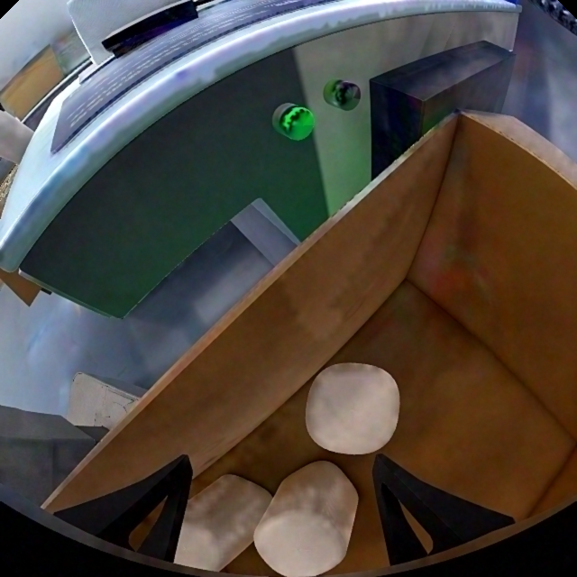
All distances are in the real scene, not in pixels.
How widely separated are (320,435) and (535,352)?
0.302 meters

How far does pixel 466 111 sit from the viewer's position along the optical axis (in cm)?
15.4

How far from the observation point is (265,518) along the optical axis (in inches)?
7.90

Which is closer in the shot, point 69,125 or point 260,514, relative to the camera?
point 69,125

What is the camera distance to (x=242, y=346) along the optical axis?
15.1 centimetres

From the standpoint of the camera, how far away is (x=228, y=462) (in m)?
0.370

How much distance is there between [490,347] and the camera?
13.29 inches

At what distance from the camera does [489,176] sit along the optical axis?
0.172m

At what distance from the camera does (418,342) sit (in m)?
0.382

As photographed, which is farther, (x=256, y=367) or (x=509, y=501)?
(x=509, y=501)

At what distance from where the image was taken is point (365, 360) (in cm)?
39.2

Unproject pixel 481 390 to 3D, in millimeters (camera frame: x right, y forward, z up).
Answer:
(299, 326, -158)

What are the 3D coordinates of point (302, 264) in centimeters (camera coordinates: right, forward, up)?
(0.7, 13.7, 1.2)

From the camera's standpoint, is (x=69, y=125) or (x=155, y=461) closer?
(x=69, y=125)

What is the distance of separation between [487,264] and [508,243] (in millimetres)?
49

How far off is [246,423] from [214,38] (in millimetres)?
370

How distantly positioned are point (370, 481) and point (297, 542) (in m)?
0.186

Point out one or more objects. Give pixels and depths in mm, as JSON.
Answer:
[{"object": "cream cup", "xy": [365, 394], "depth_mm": 223}]
